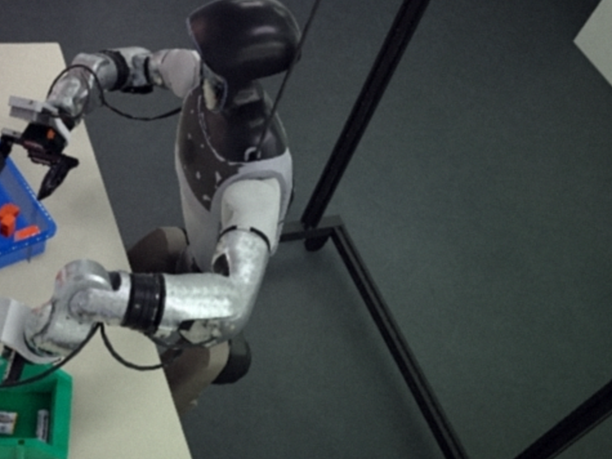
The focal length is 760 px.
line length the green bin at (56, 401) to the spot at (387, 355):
1.39 m
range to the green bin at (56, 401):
1.00 m
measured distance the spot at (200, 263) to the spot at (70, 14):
1.94 m
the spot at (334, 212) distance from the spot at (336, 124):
0.45 m
